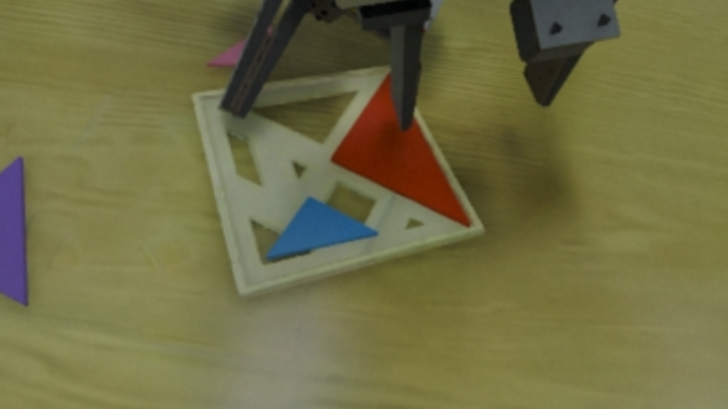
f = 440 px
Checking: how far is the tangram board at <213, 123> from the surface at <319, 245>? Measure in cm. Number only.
10
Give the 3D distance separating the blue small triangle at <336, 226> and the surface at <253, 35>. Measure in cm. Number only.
11
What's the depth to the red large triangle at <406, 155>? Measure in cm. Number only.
26
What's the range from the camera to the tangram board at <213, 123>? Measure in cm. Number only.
25
